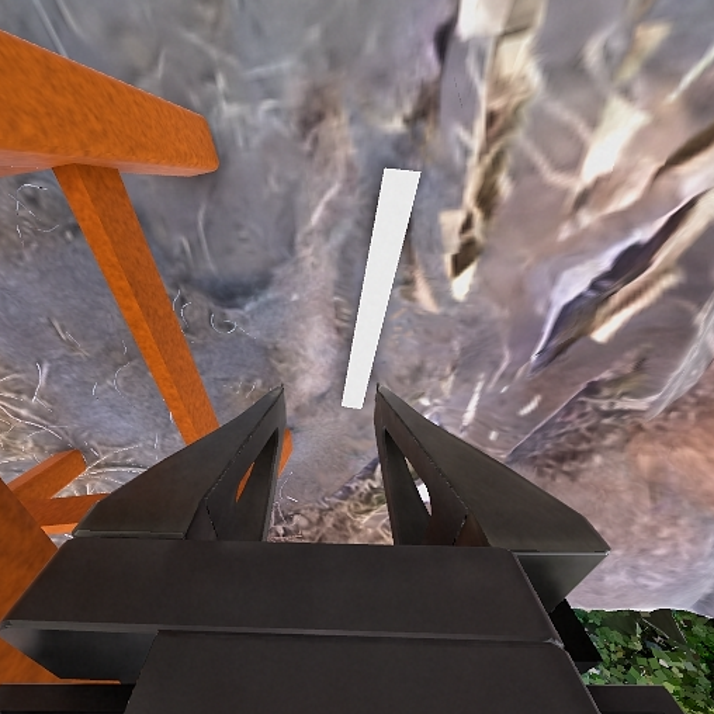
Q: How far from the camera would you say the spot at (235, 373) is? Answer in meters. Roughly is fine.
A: 0.26 meters
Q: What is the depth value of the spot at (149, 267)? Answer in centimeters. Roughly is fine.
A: 12 centimeters
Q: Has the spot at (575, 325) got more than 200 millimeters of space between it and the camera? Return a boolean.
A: true
